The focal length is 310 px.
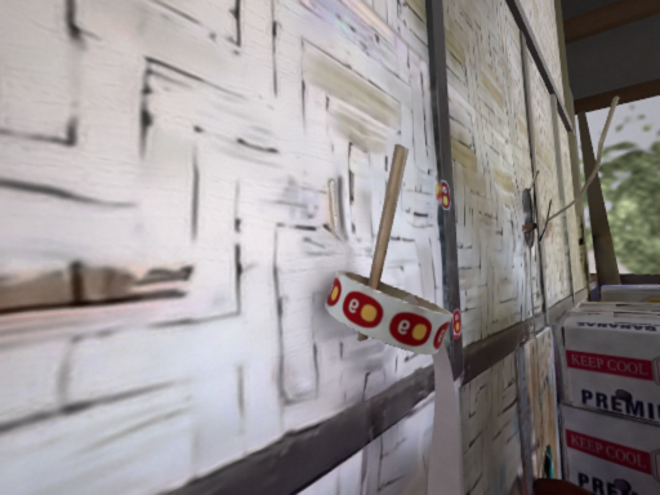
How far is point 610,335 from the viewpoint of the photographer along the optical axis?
83.4 cm

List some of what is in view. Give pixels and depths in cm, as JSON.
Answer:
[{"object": "sticker roll", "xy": [398, 322], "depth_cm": 21.5}]

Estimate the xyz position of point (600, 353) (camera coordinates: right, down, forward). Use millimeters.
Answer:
(741, 292, 848)

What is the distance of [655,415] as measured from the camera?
775 mm

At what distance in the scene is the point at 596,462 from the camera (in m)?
0.850

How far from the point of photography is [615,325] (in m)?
0.860

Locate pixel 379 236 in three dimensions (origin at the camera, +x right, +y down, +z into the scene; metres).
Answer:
(0.043, -0.009, 0.268)

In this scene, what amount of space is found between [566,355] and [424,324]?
95.9 cm

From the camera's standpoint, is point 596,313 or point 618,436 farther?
point 596,313

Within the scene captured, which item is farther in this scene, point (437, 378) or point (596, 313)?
point (596, 313)

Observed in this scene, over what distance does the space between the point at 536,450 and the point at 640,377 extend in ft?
1.295

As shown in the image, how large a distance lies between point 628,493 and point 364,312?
1.111 meters

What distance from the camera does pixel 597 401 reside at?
2.801ft

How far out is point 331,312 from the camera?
0.791 feet

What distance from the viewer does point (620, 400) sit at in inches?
32.27

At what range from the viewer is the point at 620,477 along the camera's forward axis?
0.811 m

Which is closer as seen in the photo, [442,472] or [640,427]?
[442,472]

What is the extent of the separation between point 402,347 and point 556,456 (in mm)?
954
